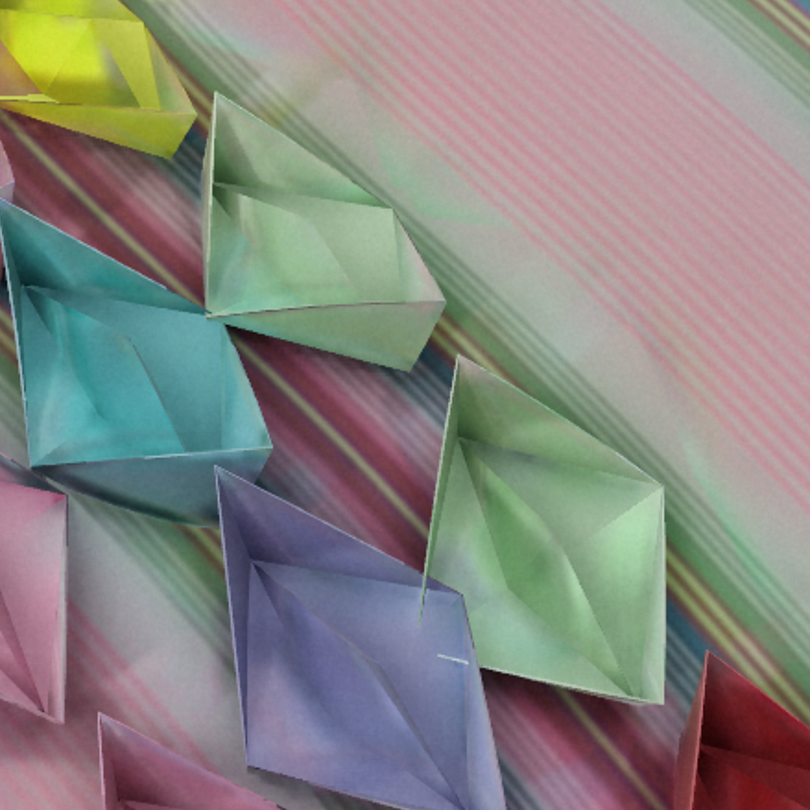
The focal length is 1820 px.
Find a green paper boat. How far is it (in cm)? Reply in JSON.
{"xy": [541, 537], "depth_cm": 30.5}
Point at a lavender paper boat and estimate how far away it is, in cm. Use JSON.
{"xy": [369, 729], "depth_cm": 30.0}
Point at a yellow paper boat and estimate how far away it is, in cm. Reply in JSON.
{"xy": [34, 67], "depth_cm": 35.6}
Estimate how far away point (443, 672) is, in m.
0.308
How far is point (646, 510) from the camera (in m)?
0.323
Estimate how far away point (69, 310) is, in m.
0.322
